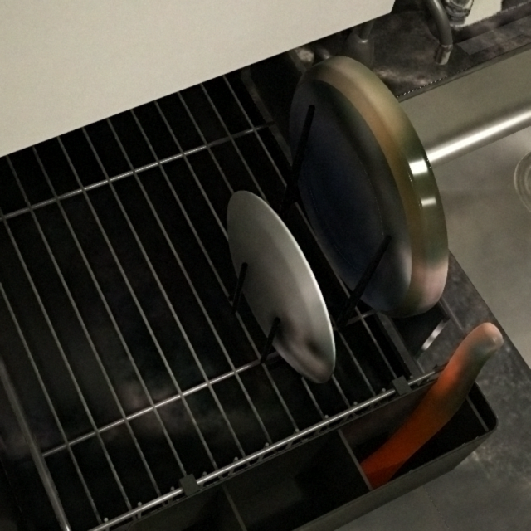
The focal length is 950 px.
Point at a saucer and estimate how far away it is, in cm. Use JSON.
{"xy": [285, 279], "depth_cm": 66.5}
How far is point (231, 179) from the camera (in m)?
0.919
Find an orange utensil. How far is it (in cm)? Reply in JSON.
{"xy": [382, 462], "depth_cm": 71.7}
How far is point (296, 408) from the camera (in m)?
0.826
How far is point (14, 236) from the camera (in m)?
0.863
